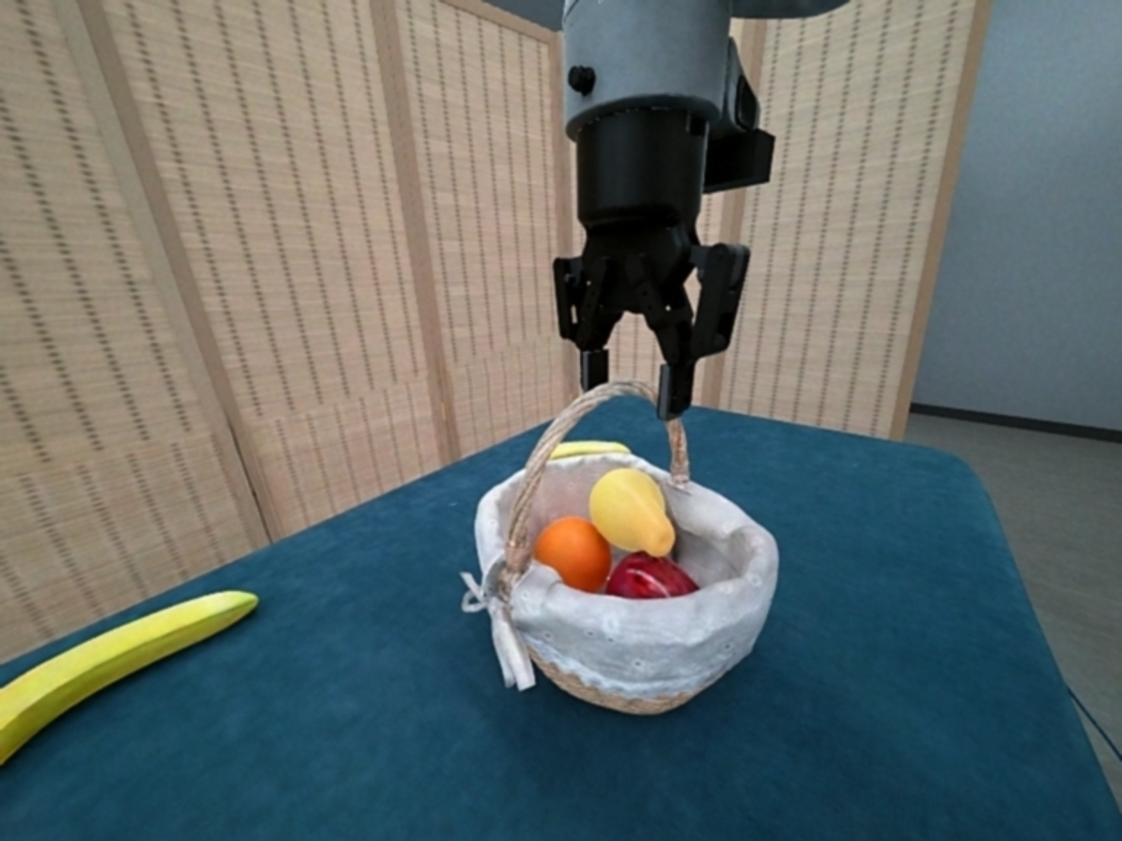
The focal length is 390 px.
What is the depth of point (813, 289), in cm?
100.2
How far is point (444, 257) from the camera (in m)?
1.103
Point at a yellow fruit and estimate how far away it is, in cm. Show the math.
Position in the image: (623, 513)
Edge pixels: (596, 527), (664, 504)
Apparent size = √((664 - 596)² + (527 - 504)²) = 72 px
True size ≈ 6.6 cm
Depth = focal length · true size / apparent size = 390 · 6.6 / 72 = 35.8 cm
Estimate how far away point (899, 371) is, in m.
0.939
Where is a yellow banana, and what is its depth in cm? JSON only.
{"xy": [97, 660], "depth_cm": 30.2}
